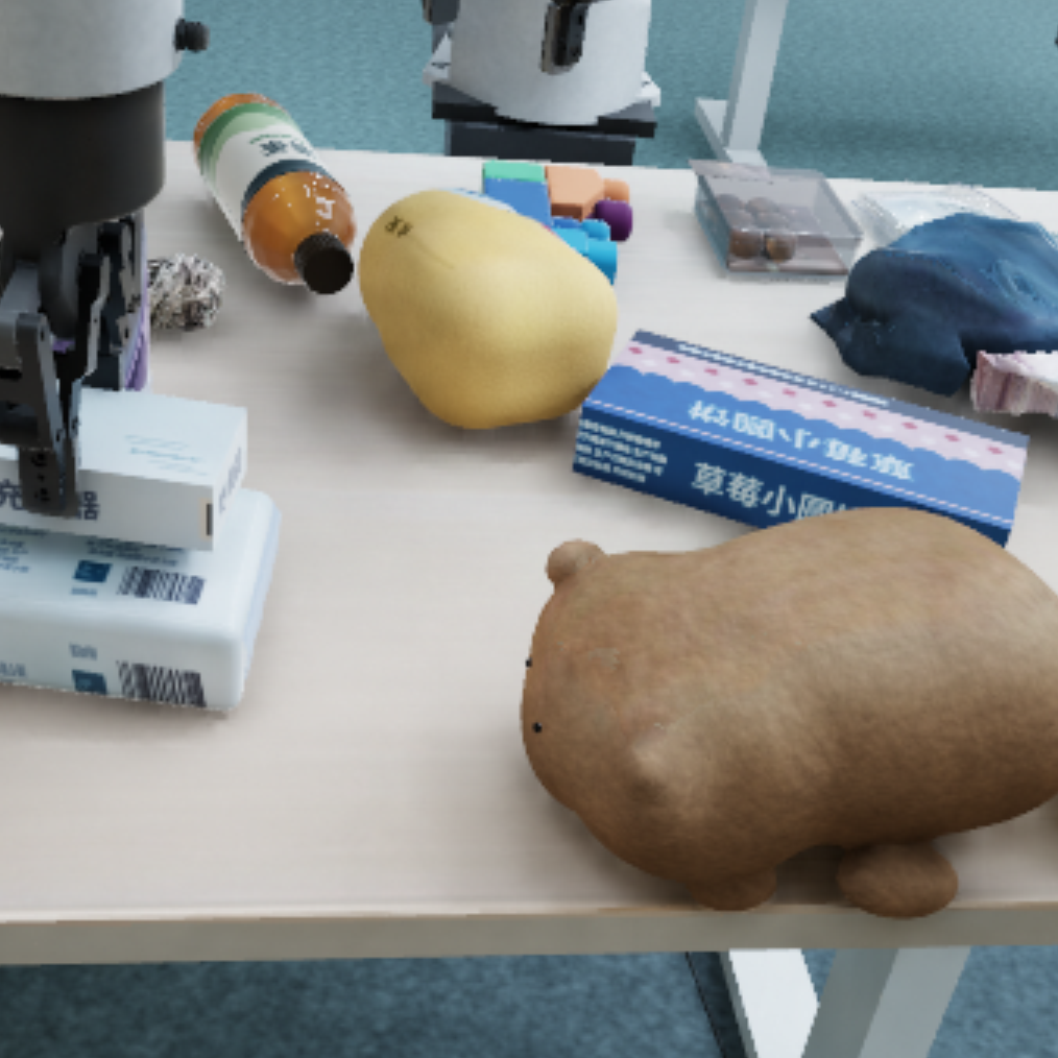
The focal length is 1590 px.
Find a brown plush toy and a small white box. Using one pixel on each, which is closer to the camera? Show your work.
Brown plush toy: pixel (978, 708), depth ~ 55.2 cm
Small white box: pixel (133, 493), depth ~ 61.0 cm
Depths: 55.2 < 61.0
Closer: brown plush toy
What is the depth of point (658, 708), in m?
0.549
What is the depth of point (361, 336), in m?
0.907
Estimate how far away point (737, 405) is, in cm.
80.7
